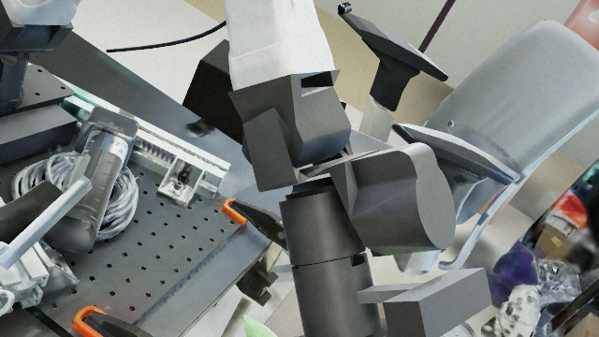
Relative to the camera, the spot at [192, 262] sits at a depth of 25.6in.
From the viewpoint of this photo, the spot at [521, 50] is 61.7in away.
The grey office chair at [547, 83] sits 56.4in from the camera.
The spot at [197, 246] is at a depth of 26.5in.
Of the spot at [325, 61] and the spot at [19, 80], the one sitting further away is the spot at [19, 80].
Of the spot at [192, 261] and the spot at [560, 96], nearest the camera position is the spot at [192, 261].
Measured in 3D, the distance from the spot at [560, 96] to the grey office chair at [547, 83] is 2.5in.
